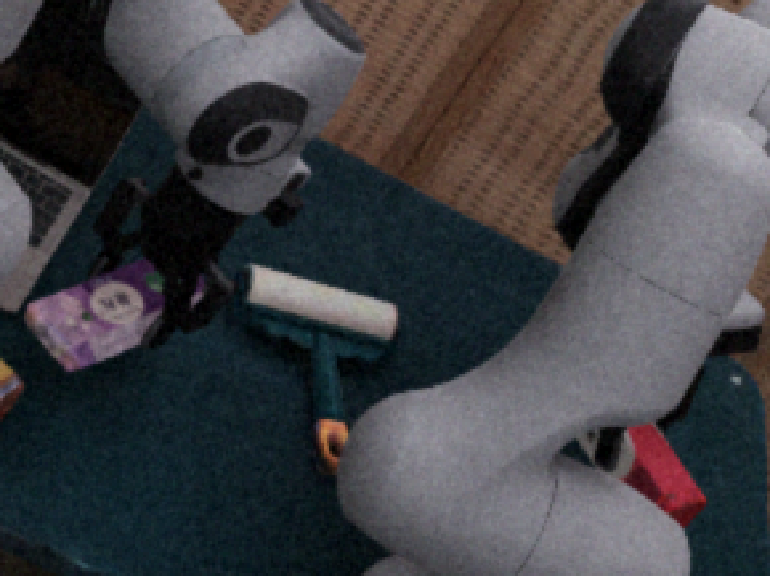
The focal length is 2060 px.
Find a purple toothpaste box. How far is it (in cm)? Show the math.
Position in the image: (80, 338)
Opposite edges: (87, 281), (116, 355)
Apparent span = √((116 − 87)² + (355 − 281)²) = 79 px
Real span ≈ 7.1 cm
Depth = focal length × real span / apparent span = 2060 × 7.1 / 79 = 185.1 cm
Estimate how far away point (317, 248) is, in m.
2.107
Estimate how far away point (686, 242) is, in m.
1.306
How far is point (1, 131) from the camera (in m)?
1.969
